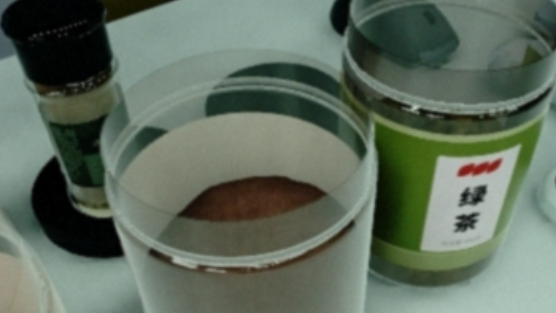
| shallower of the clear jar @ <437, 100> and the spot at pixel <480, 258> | clear jar @ <437, 100> |
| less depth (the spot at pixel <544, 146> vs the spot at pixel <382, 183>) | spot at pixel <382, 183> |
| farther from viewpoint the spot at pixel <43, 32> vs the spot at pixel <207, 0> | spot at pixel <207, 0> |
